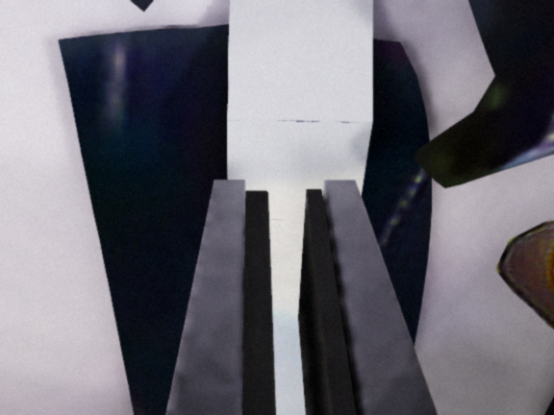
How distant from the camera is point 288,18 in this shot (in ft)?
0.311

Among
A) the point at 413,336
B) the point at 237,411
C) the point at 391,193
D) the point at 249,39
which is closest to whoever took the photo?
the point at 237,411

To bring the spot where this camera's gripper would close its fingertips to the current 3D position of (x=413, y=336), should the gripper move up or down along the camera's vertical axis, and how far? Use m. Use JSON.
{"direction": "down", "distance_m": 0.023}

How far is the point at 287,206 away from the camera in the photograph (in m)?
0.104

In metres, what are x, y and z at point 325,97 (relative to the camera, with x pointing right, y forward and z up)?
(0.007, 0.094, 0.017)

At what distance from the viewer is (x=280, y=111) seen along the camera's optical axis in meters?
0.094

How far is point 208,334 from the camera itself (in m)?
0.060

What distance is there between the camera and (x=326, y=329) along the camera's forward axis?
0.200 ft

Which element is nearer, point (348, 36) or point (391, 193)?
point (348, 36)

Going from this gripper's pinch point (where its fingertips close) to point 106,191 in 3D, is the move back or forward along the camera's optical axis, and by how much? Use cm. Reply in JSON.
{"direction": "forward", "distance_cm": 2.7}

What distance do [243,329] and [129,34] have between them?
57 mm

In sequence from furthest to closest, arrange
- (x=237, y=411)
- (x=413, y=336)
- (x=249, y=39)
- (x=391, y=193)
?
1. (x=413, y=336)
2. (x=391, y=193)
3. (x=249, y=39)
4. (x=237, y=411)

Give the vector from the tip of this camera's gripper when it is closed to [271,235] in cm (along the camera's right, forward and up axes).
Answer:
(-0.2, 2.1, 0.1)

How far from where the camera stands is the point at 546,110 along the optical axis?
83 millimetres

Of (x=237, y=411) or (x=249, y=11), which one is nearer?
(x=237, y=411)

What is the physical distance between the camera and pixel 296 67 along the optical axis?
9.4 centimetres

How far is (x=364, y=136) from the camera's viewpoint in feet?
0.315

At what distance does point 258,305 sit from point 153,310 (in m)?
0.075

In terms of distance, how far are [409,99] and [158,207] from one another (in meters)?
0.050

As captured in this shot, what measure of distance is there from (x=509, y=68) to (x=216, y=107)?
47 mm

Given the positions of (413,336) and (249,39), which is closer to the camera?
(249,39)

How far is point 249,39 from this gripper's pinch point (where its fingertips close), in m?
0.033

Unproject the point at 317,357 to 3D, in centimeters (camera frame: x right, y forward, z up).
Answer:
(0.4, 6.6, -1.6)

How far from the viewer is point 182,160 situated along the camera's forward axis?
0.111 m

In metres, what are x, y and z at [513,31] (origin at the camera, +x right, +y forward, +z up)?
(0.028, 0.076, 0.021)
